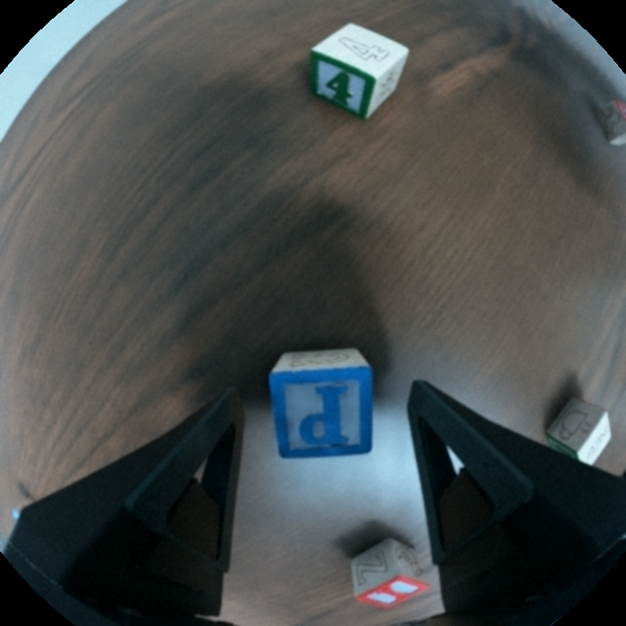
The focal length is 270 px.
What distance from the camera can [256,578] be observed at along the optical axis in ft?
0.384

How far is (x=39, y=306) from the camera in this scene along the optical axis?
0.109 metres

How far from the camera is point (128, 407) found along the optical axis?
11.1cm

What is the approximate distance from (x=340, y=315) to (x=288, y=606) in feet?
0.749

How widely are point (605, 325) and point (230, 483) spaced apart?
0.228m

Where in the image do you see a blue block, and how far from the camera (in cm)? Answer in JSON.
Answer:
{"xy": [313, 387], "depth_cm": 7.8}

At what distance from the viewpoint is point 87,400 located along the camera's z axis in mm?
111

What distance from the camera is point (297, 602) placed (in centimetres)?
11.8

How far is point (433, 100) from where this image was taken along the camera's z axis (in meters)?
0.099

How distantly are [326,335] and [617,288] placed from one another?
0.691 ft

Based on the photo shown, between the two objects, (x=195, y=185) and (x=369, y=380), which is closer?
(x=369, y=380)

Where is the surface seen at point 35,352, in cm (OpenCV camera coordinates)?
(-18.5, 2.6, 11.1)

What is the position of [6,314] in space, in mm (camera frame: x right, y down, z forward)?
(-235, 1, 111)

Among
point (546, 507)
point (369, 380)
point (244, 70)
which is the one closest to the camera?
point (546, 507)

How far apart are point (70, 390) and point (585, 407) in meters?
0.301

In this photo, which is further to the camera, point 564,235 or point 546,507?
point 564,235

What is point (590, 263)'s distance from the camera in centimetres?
10.2

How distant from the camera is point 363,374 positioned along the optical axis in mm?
77
